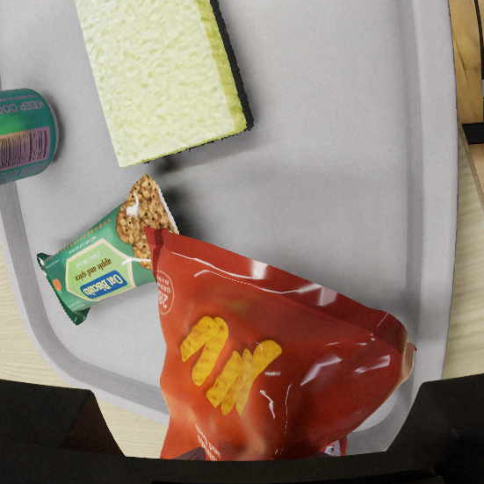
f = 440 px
1. Is the green snack bar at (117,258) positioned to the left or right of the gripper in this frame?
left
2. The green soda can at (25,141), relative to the gripper: left side or right side?
left
3. So how far away from us is the green snack bar at (117,258) in this picture (centimetres)?
about 22.4 centimeters
4. Moving forward 6 centimeters along where it's aimed, does the hand stay short of the green soda can?
yep
